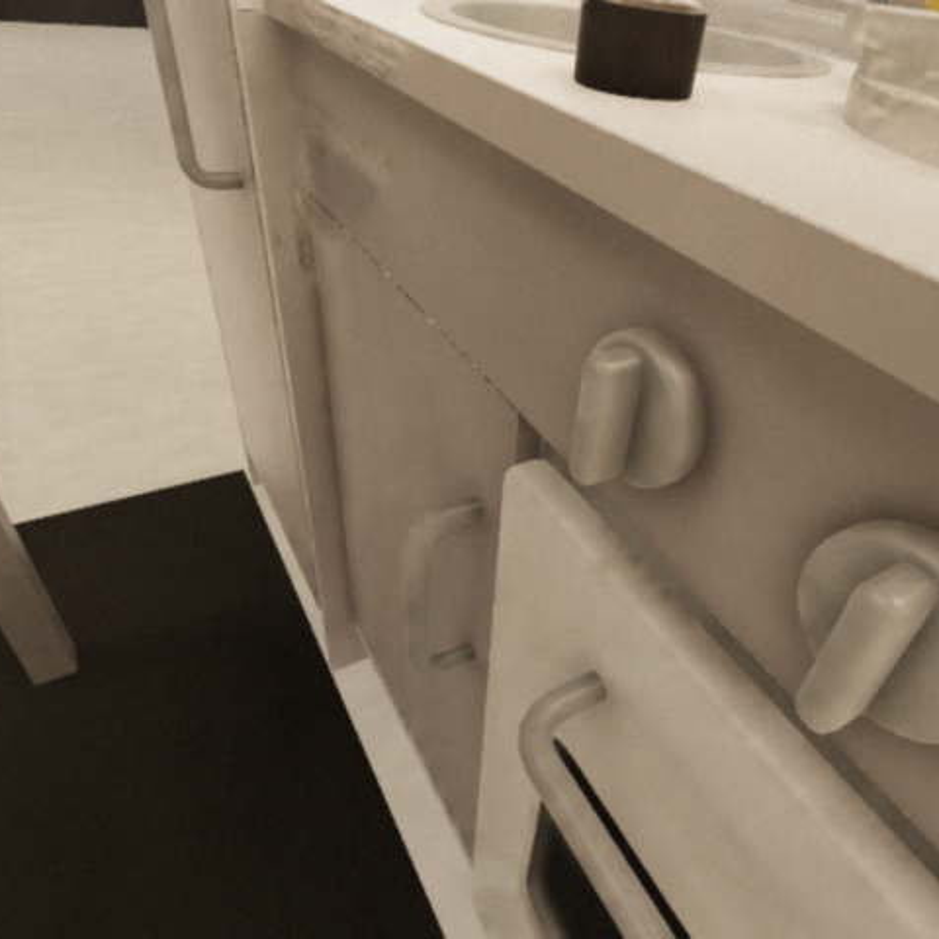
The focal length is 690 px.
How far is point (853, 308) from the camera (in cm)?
10.1
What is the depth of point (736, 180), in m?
0.115
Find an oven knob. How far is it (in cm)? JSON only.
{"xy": [873, 599], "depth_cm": 9.8}
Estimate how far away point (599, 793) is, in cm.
21.4
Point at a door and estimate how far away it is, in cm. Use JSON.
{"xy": [188, 51], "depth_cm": 42.5}
